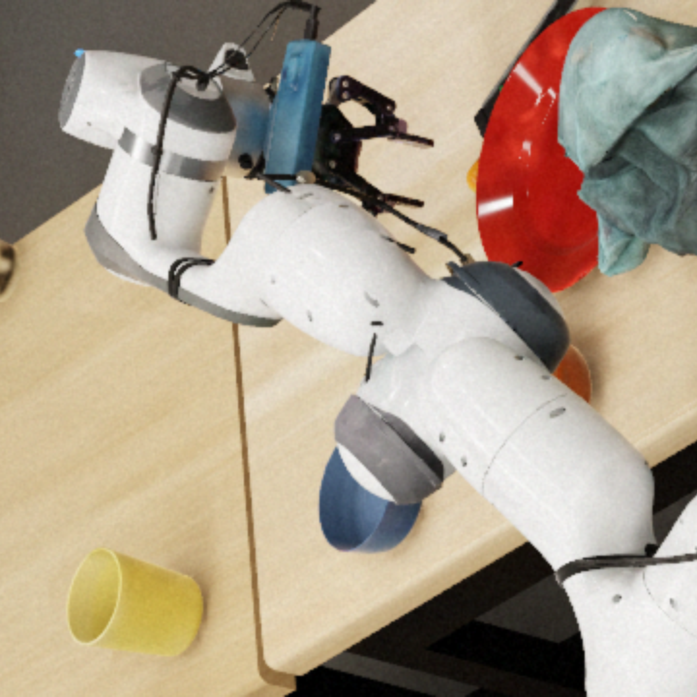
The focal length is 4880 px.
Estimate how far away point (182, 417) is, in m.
4.809
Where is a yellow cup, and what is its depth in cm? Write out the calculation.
Pixel: (142, 605)
Edges: (69, 587), (197, 630)
Span in pixels = √((197 - 69)² + (630 - 587)²) = 135 px
Physical span ≈ 13.2 cm
Distance = focal length × physical span / span in pixels = 4880 × 13.2 / 135 = 477.2 cm
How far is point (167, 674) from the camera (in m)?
4.723
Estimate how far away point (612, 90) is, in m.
4.080
